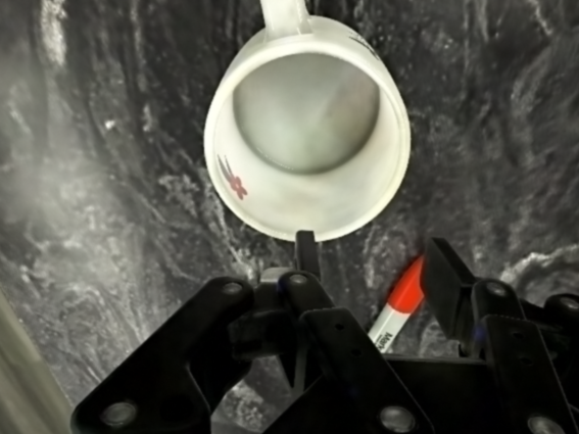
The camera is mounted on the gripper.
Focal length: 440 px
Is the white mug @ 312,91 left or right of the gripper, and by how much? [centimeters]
left 1.7 centimeters
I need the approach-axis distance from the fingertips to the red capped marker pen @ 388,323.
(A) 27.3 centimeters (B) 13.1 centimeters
(B) 13.1 centimeters
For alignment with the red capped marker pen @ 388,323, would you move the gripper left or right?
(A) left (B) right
(B) right
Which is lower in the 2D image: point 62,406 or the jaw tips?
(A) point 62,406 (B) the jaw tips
(A) point 62,406
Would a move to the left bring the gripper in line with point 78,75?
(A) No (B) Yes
(B) Yes
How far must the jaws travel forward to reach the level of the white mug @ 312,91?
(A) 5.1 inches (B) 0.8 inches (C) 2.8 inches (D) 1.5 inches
(A) 5.1 inches
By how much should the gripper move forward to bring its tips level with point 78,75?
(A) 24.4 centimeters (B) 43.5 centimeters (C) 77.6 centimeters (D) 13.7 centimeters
(D) 13.7 centimeters
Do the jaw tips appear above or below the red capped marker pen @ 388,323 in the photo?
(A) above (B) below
(A) above
